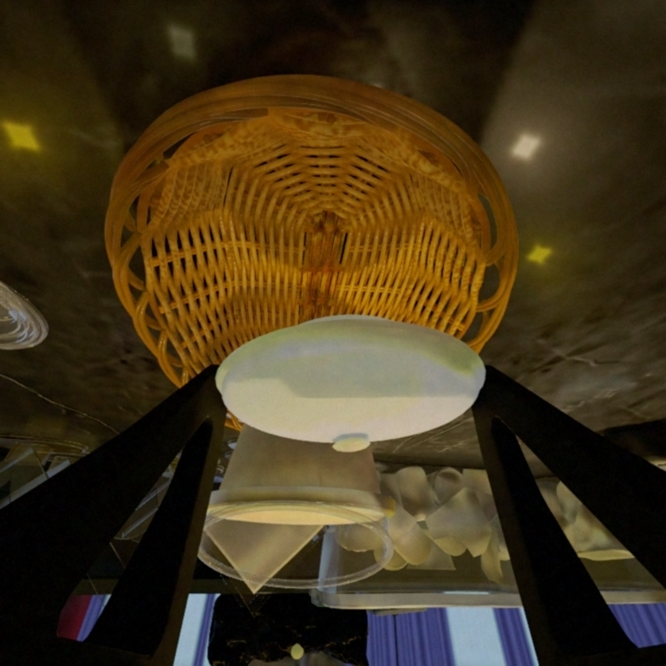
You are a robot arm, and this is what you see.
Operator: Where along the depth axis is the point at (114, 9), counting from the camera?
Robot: It's 8.9 cm away.
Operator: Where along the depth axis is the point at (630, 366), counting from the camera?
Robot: It's 24.7 cm away.
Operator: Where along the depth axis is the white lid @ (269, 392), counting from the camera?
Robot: It's 8.6 cm away.
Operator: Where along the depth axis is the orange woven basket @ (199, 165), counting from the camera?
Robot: It's 9.9 cm away.
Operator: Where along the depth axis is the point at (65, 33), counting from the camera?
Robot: It's 9.4 cm away.
